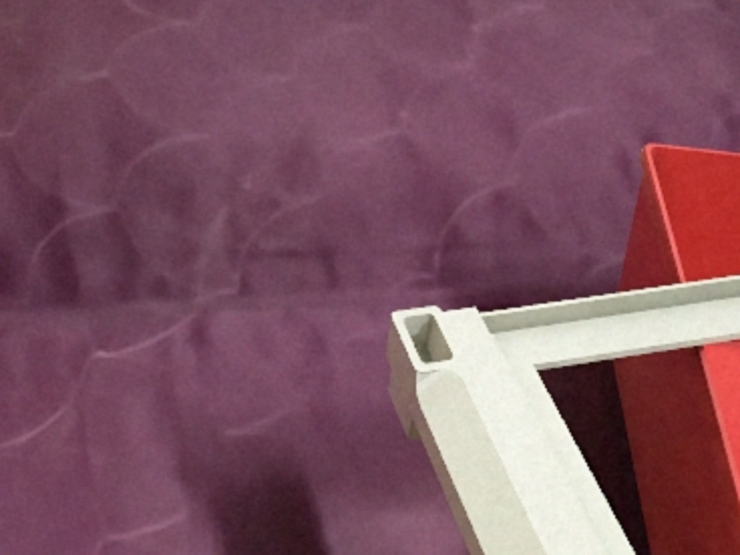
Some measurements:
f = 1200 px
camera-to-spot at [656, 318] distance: 0.656m
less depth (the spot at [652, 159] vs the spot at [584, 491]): the spot at [584, 491]
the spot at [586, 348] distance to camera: 0.634m
